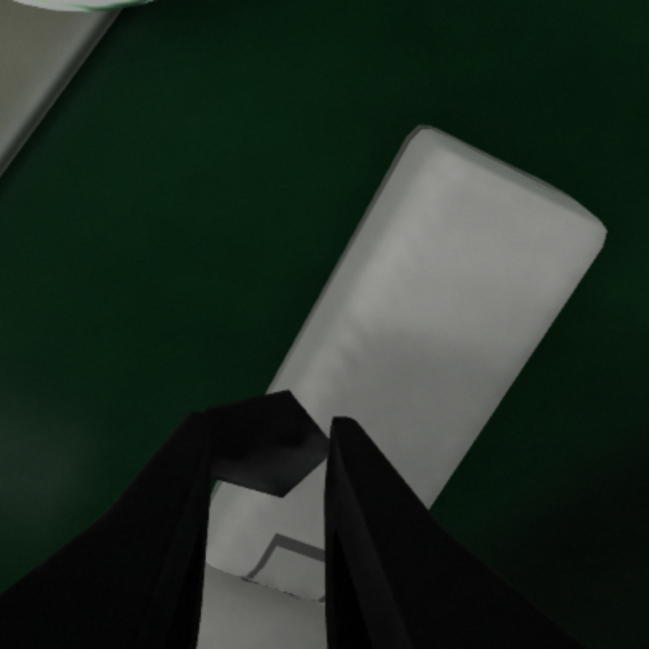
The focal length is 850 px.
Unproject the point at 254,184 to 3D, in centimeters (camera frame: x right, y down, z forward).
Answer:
(-1.5, -3.1, 18.4)

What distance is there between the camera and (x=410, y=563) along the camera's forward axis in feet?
0.246

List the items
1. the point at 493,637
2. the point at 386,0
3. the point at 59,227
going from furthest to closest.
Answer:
the point at 59,227 → the point at 386,0 → the point at 493,637

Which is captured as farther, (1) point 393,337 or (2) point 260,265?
(2) point 260,265

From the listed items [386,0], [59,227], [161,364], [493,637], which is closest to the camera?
[493,637]

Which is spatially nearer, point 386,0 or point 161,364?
point 386,0

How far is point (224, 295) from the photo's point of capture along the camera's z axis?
20.0 cm

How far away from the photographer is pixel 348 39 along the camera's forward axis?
168 millimetres

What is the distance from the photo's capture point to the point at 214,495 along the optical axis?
8.06 inches

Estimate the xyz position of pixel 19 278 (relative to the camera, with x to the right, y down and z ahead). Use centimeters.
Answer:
(-7.1, -1.1, 19.5)

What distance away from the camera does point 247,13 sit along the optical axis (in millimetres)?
164

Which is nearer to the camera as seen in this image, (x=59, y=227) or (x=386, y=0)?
(x=386, y=0)

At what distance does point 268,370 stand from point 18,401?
6.5cm

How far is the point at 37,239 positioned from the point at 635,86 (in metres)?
0.134

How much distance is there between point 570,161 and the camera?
0.185 metres

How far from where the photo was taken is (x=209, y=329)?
20.5 cm

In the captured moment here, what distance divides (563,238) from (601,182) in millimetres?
33

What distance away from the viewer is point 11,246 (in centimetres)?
19.0

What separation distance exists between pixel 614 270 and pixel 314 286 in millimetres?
70

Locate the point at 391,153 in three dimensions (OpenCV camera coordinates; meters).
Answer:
(0.014, -0.037, 0.182)

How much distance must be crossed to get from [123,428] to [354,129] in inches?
3.91

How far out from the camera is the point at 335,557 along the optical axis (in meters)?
0.106

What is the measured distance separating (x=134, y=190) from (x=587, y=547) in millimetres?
164
